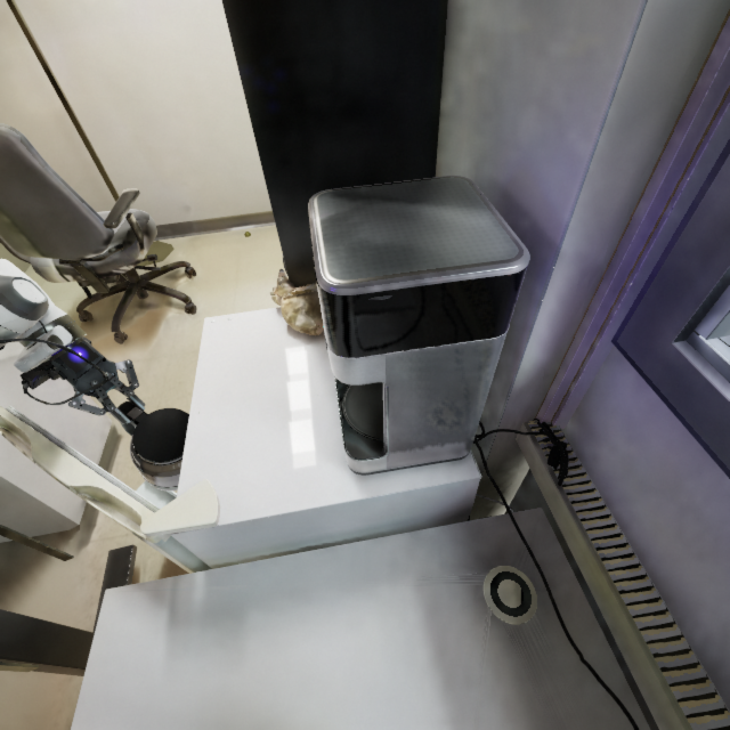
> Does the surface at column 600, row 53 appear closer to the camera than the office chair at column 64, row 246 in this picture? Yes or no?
yes
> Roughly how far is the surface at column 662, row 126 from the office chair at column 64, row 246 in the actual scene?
1923 millimeters
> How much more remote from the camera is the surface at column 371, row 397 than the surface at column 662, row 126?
323 millimeters
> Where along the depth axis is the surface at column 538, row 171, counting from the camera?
418 millimeters
